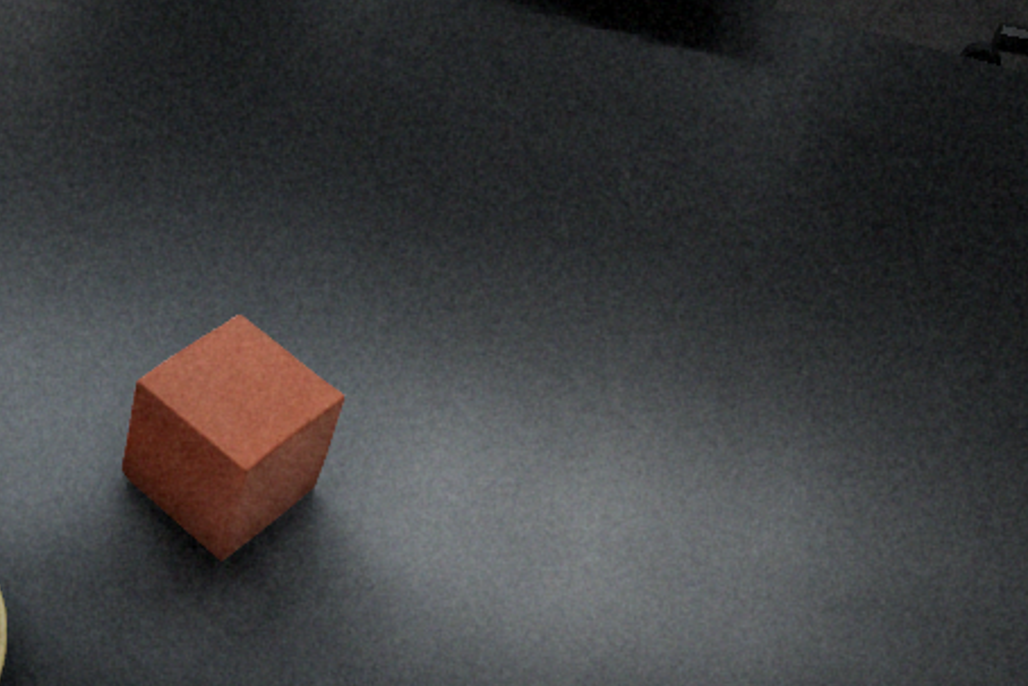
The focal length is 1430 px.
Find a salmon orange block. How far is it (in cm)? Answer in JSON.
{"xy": [254, 431], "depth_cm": 31.9}
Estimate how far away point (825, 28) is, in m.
0.571
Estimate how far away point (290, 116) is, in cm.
45.9
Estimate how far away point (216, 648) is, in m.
0.321
